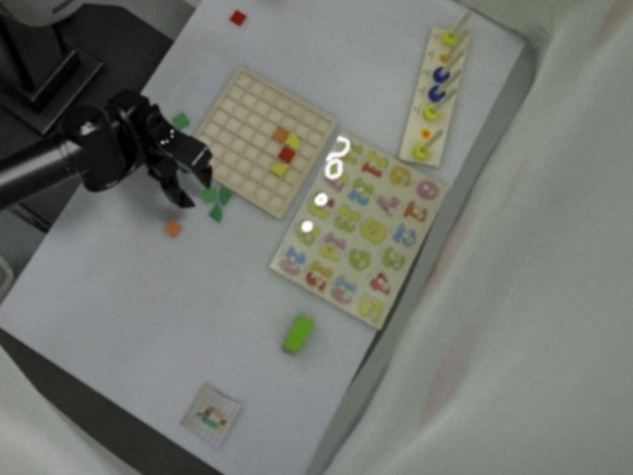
What's the camera depth reading for the wooden number puzzle board at column 352, row 199?
It's about 1.60 m away.
What's the camera depth reading for the wooden grid board at column 228, row 140?
It's about 1.65 m away.
What's the camera depth reading for the wooden peg stand?
It's about 1.65 m away.
What's the camera depth reading for the small picture card?
It's about 1.49 m away.
Let's figure out how wide the small picture card is.
I'd estimate 0.08 m.
Determine the physical width of the wooden number puzzle board at column 352, row 199.
About 0.22 m across.
